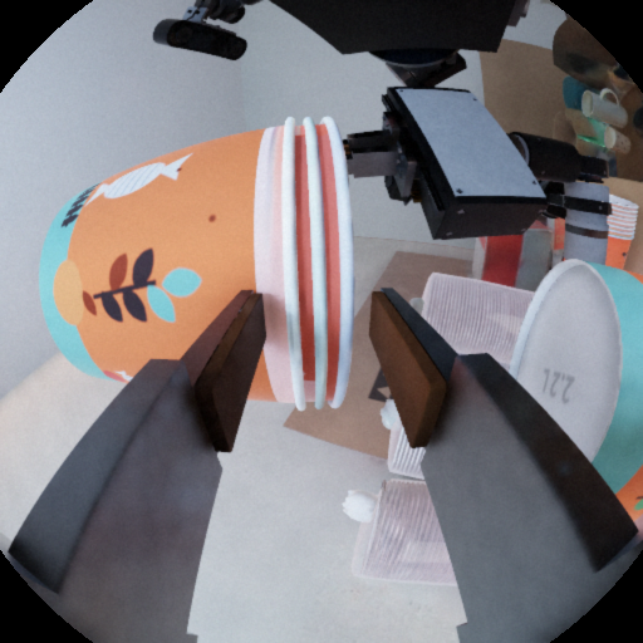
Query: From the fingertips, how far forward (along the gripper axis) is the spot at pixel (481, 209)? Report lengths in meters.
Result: 0.074 meters
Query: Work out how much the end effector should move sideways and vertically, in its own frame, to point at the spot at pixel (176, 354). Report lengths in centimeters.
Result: Left 5.5 centimeters, then down 1.8 centimeters
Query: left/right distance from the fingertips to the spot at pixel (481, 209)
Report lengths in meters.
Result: Right 0.101 meters
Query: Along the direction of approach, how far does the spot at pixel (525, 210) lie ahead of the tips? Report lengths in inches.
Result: 2.9 inches
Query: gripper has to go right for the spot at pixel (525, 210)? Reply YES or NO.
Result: YES
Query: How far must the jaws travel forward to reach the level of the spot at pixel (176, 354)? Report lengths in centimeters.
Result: 0.6 centimeters
